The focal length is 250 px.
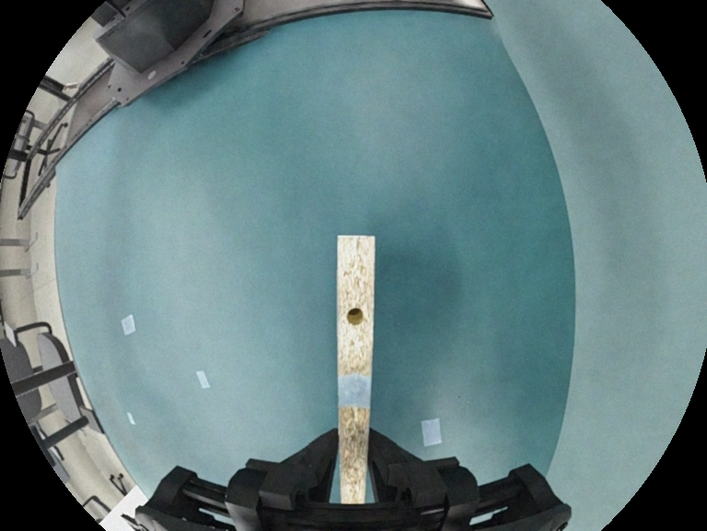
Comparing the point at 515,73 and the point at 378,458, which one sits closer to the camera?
the point at 378,458

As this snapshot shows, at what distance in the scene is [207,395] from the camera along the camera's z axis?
0.635ft

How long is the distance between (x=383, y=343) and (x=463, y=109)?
0.218 metres

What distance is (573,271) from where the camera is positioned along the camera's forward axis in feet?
0.606

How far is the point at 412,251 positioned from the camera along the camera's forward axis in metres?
0.187

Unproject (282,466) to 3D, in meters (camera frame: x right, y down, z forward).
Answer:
(-0.027, 0.076, 0.071)

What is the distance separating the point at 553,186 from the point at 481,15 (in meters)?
0.225

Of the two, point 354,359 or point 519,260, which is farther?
point 519,260

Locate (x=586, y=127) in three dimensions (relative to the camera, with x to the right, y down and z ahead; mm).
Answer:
(212, -125, 130)

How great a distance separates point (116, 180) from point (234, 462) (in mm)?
354

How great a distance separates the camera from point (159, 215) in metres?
0.189

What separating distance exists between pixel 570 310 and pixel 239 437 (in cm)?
36.2

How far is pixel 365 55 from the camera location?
18.2 cm

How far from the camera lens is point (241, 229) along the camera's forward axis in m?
0.188

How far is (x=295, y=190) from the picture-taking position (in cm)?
18.7

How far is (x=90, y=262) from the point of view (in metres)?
0.193

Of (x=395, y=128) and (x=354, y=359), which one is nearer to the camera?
(x=354, y=359)
